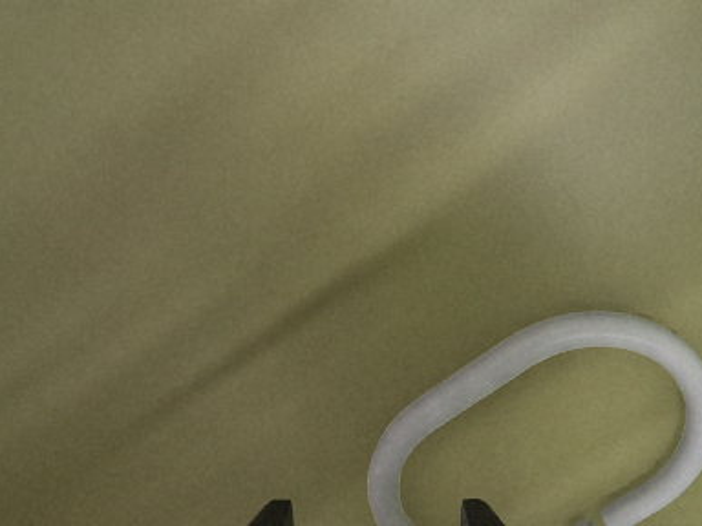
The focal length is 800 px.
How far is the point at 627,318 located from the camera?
10.7cm

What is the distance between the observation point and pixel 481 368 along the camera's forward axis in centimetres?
11.1

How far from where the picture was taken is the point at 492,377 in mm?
110

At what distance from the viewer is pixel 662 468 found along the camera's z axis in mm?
120

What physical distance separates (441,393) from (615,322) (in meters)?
0.03

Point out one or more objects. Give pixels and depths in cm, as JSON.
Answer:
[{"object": "white plastic ring", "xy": [680, 466], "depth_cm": 11.6}]

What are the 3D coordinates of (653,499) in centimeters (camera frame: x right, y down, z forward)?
(4.6, 3.6, 11.9)

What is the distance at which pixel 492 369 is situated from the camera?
110 mm

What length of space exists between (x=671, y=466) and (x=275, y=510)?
6.0cm

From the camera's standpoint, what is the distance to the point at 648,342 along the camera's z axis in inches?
4.21

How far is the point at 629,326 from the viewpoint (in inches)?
4.20

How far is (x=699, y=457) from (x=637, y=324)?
0.03 metres

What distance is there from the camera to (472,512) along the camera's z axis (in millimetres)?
102

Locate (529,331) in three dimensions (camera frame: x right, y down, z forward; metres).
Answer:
(0.025, 0.009, 0.109)
